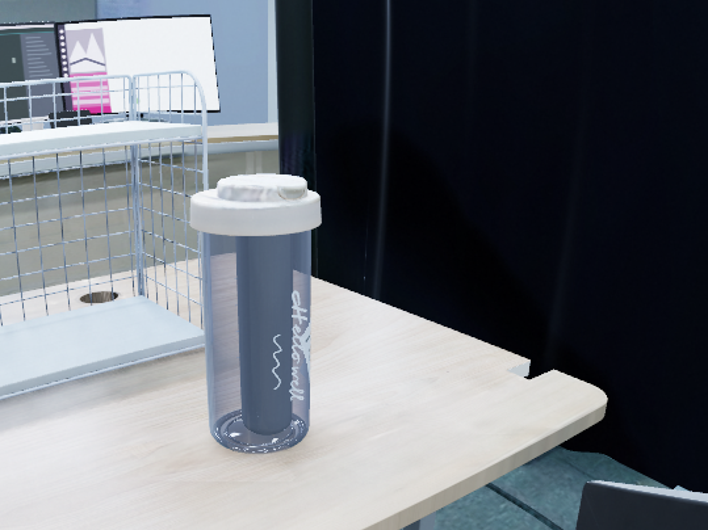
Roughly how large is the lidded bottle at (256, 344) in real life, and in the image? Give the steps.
Real span ≈ 18.1 cm
Edge pixels: (256, 174), (256, 453)
Apparent span = 453 − 174 = 279 px
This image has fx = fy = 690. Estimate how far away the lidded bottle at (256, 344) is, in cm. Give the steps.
Distance from the camera = focal length × real span ÷ apparent span = 690 × 18.1 ÷ 279 = 44.8 cm
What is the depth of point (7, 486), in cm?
41.9
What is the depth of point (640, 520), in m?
0.09
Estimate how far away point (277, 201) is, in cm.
39.7
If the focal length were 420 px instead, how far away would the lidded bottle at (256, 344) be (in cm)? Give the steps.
Distance from the camera = focal length × real span ÷ apparent span = 420 × 18.1 ÷ 279 = 27.2 cm
